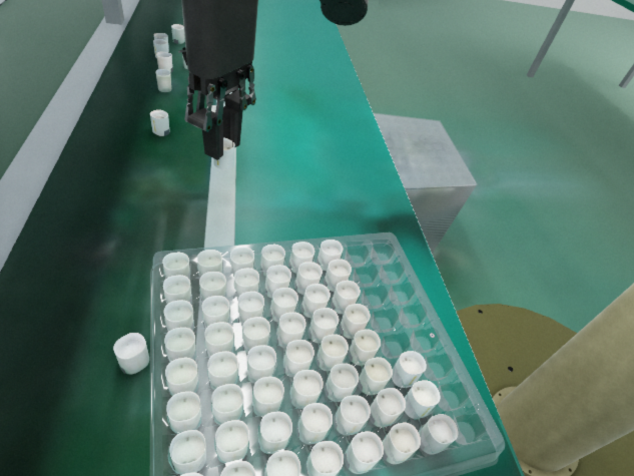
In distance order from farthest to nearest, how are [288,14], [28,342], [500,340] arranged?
1. [288,14]
2. [500,340]
3. [28,342]

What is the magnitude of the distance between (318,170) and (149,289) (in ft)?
1.182

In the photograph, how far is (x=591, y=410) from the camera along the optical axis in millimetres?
655

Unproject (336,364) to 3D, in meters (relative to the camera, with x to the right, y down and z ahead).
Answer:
(0.021, 0.140, 0.458)

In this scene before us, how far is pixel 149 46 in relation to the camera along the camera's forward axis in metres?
0.982

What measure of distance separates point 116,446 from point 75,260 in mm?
248

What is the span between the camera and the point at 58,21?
39.50 inches

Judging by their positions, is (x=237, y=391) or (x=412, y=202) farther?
(x=412, y=202)

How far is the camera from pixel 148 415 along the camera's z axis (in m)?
0.412

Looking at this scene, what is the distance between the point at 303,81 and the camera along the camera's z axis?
982 mm

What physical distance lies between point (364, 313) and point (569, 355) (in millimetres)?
421

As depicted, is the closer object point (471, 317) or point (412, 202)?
point (471, 317)

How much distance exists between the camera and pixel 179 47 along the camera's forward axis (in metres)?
1.004

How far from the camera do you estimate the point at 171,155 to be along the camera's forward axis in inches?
27.82

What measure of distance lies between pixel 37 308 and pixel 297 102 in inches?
25.07

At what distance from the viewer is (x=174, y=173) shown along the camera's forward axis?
2.215ft

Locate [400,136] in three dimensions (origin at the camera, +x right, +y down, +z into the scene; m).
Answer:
(0.285, -0.347, 1.417)

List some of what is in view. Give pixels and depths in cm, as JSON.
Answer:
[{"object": "white casing", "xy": [228, 158], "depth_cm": 57.5}]
